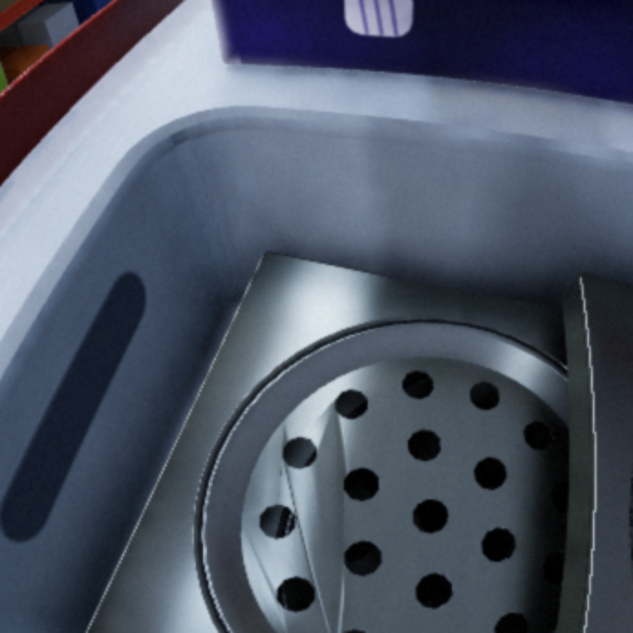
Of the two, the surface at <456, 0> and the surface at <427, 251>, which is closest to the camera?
The surface at <427, 251> is closest.
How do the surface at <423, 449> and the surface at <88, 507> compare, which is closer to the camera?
Going with the surface at <88, 507>.
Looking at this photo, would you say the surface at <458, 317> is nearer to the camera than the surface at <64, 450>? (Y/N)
N.
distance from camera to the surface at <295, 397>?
The camera is 9.9 cm from the surface at <295, 397>.
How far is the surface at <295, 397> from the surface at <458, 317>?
Best guess: 3.8 cm.
